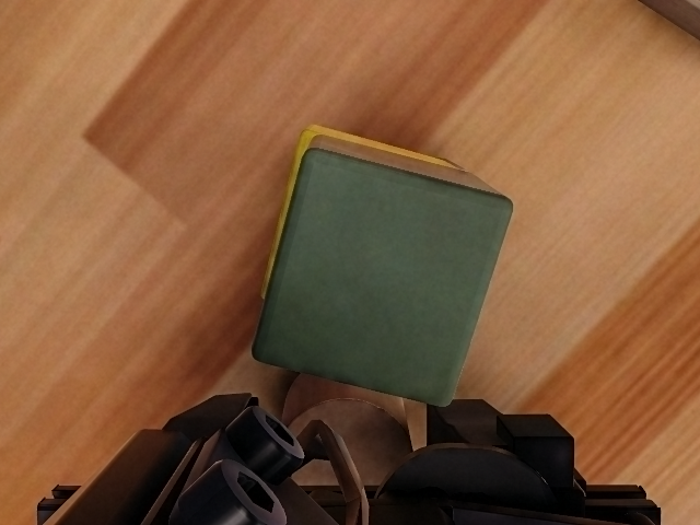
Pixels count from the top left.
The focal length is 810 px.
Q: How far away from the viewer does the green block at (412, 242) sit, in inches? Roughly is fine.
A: Approximately 4 in.
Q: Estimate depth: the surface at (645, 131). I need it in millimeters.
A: It's 180 mm away.
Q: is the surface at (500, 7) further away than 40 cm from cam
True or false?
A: False.
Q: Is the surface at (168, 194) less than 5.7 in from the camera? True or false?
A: False.
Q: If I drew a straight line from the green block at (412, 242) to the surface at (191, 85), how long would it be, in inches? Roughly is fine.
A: ~4 in
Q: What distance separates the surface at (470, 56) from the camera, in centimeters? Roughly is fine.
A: It's about 18 cm away.
